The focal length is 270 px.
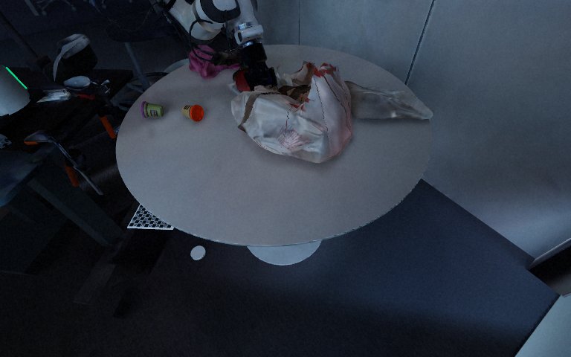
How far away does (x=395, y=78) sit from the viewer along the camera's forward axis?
1.007m

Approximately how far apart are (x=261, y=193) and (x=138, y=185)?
12.74 inches

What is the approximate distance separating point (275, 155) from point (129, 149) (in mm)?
431

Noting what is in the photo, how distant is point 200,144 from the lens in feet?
2.599

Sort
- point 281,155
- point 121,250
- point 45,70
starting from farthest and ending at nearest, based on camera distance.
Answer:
point 121,250
point 45,70
point 281,155

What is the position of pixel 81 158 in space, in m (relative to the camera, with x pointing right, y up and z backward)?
(-0.573, 0.057, -0.750)

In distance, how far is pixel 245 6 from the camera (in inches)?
29.67

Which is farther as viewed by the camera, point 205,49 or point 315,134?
point 205,49

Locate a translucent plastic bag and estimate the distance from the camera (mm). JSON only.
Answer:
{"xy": [381, 104], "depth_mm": 835}

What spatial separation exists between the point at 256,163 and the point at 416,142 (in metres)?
0.468

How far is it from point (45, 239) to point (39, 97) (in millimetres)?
888

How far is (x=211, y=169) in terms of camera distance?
0.725m

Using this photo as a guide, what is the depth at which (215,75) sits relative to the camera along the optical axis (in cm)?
104.6

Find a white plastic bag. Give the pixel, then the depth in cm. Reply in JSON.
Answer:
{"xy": [325, 130], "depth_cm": 67.1}

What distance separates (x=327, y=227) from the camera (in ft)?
1.977

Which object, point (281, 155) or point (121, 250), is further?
point (121, 250)

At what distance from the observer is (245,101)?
2.296ft

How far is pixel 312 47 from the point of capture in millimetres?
1189

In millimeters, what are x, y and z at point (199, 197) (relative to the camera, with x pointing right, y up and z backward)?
(-214, -47, -666)
